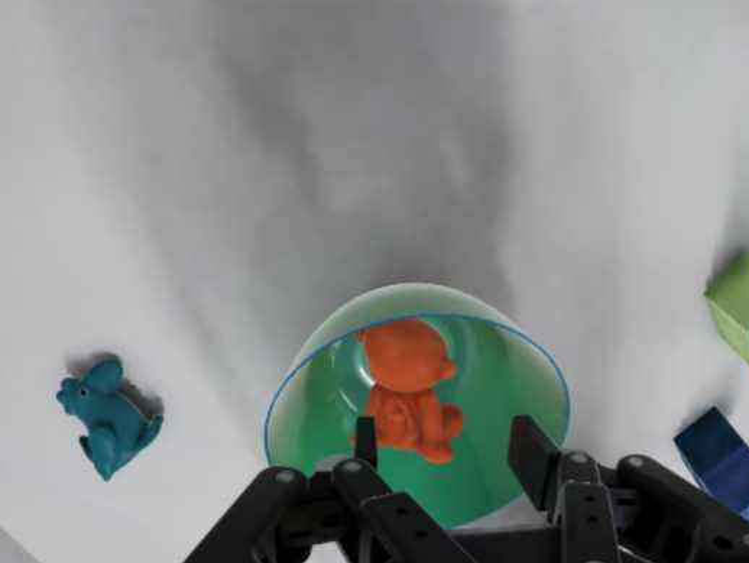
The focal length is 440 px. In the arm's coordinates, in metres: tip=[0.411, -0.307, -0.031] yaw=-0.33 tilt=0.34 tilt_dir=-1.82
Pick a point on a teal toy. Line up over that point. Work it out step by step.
Teal toy: pixel (109, 442)
Going straight down, the gripper lands at: (420, 340)
Gap right in the image ~ -0.196 m
Gap up in the image ~ -0.072 m
Image right, in the arm's axes = (cos(yaw), sin(yaw)) = (cos(-0.33), sin(-0.33)) = (0.946, -0.324)
Image up, in the arm's axes = (-sin(yaw), cos(yaw)) = (0.324, 0.946)
Move = gap right * image right + gap up * image up = -0.196 * (0.946, -0.324) + (-0.072) * (0.324, 0.946) = (-0.209, -0.005) m
Target = tip + move = (0.411, -0.307) + (-0.209, -0.005) = (0.202, -0.312) m
Distance to move = sqrt((-0.209)**2 + (-0.005)**2) = 0.209 m
Lined up to begin with (within 0.02 m)? 0.209 >= 0.02, so no
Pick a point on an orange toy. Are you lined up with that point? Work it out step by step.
Orange toy: pixel (399, 420)
Going straight down, the gripper lands at: (420, 340)
Gap right in the image ~ -0.008 m
Gap up in the image ~ -0.050 m
Image right, in the arm's axes = (cos(yaw), sin(yaw)) = (cos(-0.33), sin(-0.33)) = (0.946, -0.324)
Image up, in the arm's axes = (-sin(yaw), cos(yaw)) = (0.324, 0.946)
Move = gap right * image right + gap up * image up = -0.008 * (0.946, -0.324) + (-0.050) * (0.324, 0.946) = (-0.024, -0.045) m
Target = tip + move = (0.411, -0.307) + (-0.024, -0.045) = (0.387, -0.352) m
Distance to move = sqrt((-0.024)**2 + (-0.045)**2) = 0.051 m
Lined up (within 0.02 m)? 0.051 >= 0.02, so no
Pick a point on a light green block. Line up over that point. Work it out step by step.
Light green block: pixel (741, 308)
Going straight down, the gripper lands at: (420, 340)
Gap right in the image ~ 0.228 m
Gap up in the image ~ 0.024 m
Image right, in the arm's axes = (cos(yaw), sin(yaw)) = (cos(-0.33), sin(-0.33)) = (0.946, -0.324)
Image up, in the arm's axes = (-sin(yaw), cos(yaw)) = (0.324, 0.946)
Move = gap right * image right + gap up * image up = 0.228 * (0.946, -0.324) + 0.024 * (0.324, 0.946) = (0.223, -0.051) m
Target = tip + move = (0.411, -0.307) + (0.223, -0.051) = (0.634, -0.358) m
Distance to move = sqrt(0.223**2 + (-0.051)**2) = 0.229 m
Lined up to begin with (within 0.02 m)? 0.229 >= 0.02, so no
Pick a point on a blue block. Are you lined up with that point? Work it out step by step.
Blue block: pixel (717, 432)
Going straight down, the gripper lands at: (420, 340)
Gap right in the image ~ 0.296 m
Gap up in the image ~ -0.107 m
Image right, in the arm's axes = (cos(yaw), sin(yaw)) = (cos(-0.33), sin(-0.33)) = (0.946, -0.324)
Image up, in the arm's axes = (-sin(yaw), cos(yaw)) = (0.324, 0.946)
Move = gap right * image right + gap up * image up = 0.296 * (0.946, -0.324) + (-0.107) * (0.324, 0.946) = (0.245, -0.197) m
Target = tip + move = (0.411, -0.307) + (0.245, -0.197) = (0.656, -0.504) m
Distance to move = sqrt(0.245**2 + (-0.197)**2) = 0.314 m
Lined up (within 0.02 m)? 0.314 >= 0.02, so no
